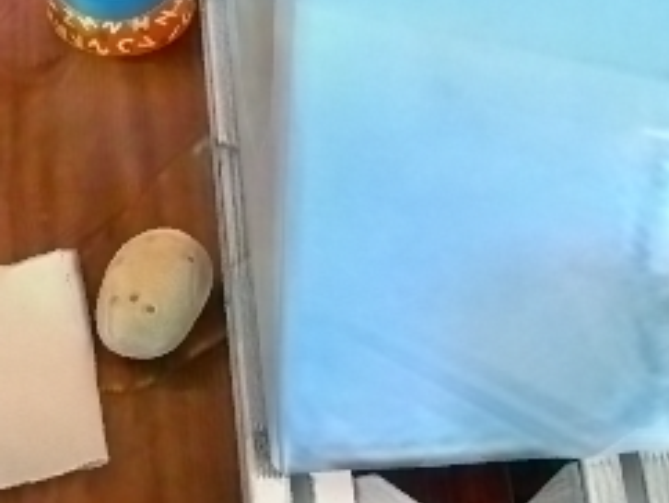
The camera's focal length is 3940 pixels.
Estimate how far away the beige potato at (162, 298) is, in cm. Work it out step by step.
Real size ~ 4.1 cm
Endpoints: (106, 271), (198, 316)
Apparent size = sqrt((198 - 106)**2 + (316 - 271)**2) = 102 px
Depth = focal length * real size / apparent size = 3940 * 4.1 / 102 = 158.4 cm
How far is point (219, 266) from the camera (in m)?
1.612
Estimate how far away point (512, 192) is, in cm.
138.9
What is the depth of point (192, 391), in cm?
156.3
